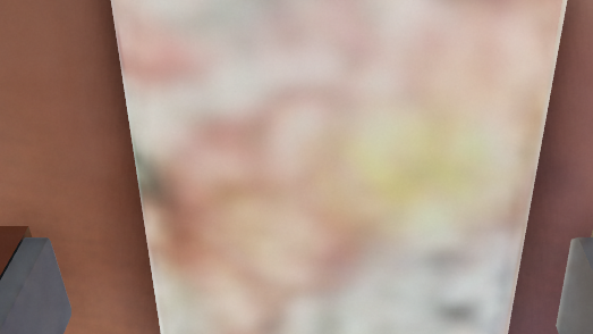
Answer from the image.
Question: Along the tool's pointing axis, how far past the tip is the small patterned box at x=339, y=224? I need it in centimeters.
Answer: about 0.7 centimeters

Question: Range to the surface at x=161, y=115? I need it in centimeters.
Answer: about 9.2 centimeters

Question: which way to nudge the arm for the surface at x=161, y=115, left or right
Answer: left

